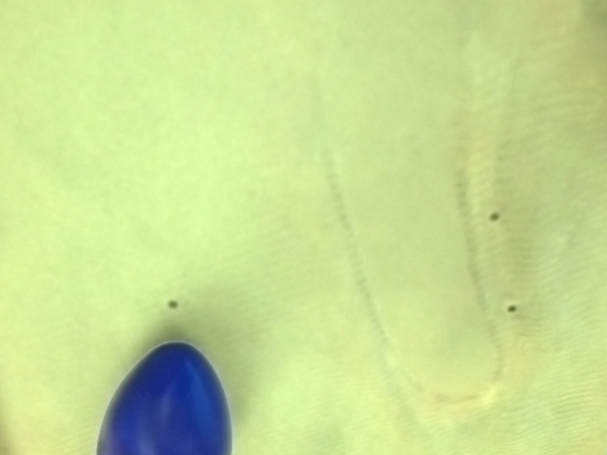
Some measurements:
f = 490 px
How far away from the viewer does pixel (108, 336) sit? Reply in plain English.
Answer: Approximately 0.144 m.
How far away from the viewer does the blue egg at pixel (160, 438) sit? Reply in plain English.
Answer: Approximately 0.116 m.
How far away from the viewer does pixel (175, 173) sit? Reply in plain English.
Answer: Approximately 0.124 m.
